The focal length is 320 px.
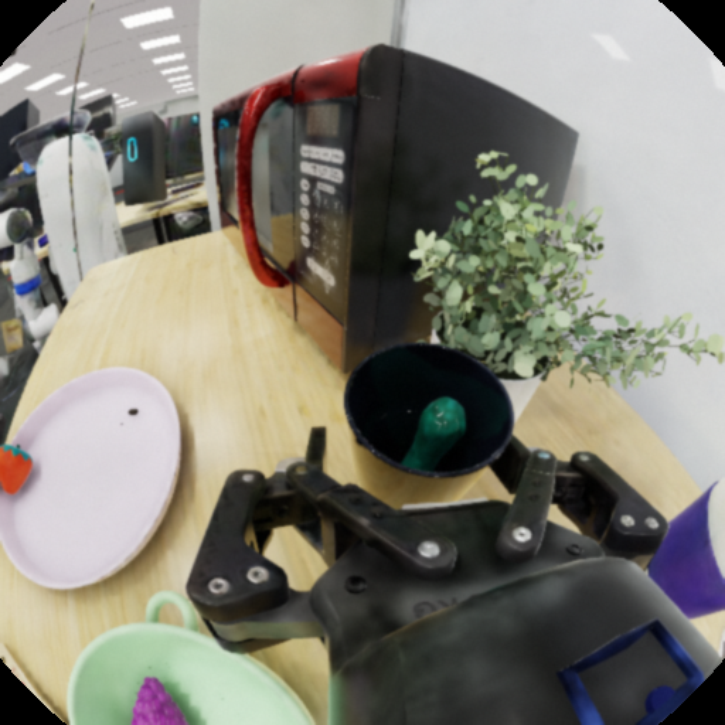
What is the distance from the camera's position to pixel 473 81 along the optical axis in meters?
0.169

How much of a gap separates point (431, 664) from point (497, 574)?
0.044 meters

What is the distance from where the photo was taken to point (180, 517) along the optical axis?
0.677ft

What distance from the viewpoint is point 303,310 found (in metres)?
0.326

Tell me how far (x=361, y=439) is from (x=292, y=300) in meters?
0.250

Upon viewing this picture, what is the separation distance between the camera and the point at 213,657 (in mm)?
128

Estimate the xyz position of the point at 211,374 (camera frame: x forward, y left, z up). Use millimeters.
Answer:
(324, 164, -13)

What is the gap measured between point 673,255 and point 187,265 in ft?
2.499

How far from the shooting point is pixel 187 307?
1.379ft

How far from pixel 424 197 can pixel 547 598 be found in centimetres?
24.6

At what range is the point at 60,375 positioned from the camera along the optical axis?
12.02 inches

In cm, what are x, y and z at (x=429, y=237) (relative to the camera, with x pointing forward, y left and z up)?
(15.7, -3.5, 6.5)

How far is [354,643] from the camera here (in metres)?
0.046

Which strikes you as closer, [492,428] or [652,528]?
[652,528]

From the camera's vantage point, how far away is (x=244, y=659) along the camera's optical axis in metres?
0.104

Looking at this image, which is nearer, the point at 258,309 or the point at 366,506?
the point at 366,506

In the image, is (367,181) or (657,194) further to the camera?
(657,194)
